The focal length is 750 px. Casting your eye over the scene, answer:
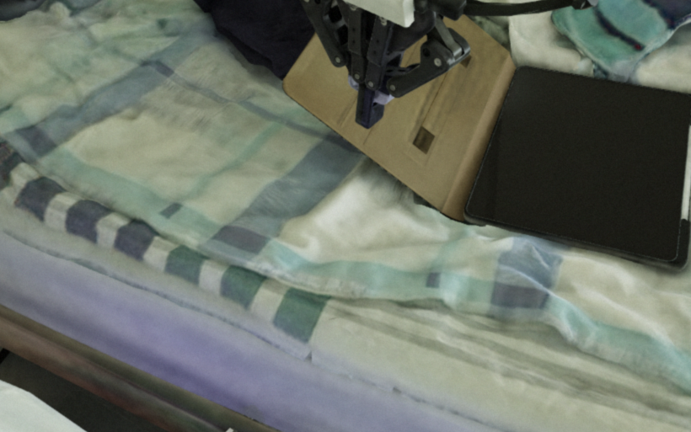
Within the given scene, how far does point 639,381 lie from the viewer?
0.664 m

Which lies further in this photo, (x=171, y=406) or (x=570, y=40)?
(x=570, y=40)

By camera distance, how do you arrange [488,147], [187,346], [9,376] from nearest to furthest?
[187,346] < [488,147] < [9,376]

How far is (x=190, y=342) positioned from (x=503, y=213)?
1.173ft

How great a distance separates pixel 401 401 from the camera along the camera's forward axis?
693mm

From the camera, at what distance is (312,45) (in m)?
0.811

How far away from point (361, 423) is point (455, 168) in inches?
11.91

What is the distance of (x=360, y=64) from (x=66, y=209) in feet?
1.405

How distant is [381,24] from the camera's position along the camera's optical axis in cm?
48.4

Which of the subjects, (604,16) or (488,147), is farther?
(604,16)

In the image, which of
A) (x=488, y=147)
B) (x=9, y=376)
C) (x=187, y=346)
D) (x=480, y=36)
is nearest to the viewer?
(x=187, y=346)

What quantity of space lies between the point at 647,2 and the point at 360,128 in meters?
0.465

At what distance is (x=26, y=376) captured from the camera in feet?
5.764

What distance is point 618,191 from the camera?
822mm

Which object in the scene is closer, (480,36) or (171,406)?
(171,406)

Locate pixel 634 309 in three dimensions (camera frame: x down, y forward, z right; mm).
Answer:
(87, 706, 268)

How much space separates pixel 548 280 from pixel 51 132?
57.6cm

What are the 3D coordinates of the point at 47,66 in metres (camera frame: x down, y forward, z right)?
(-0.194, 0.955, -0.385)

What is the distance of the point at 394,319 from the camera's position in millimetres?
705

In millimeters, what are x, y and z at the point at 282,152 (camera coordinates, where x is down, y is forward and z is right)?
(-75, 876, -74)

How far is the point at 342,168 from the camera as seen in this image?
0.857 metres

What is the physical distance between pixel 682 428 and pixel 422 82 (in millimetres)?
375

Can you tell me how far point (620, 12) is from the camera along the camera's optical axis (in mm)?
1004
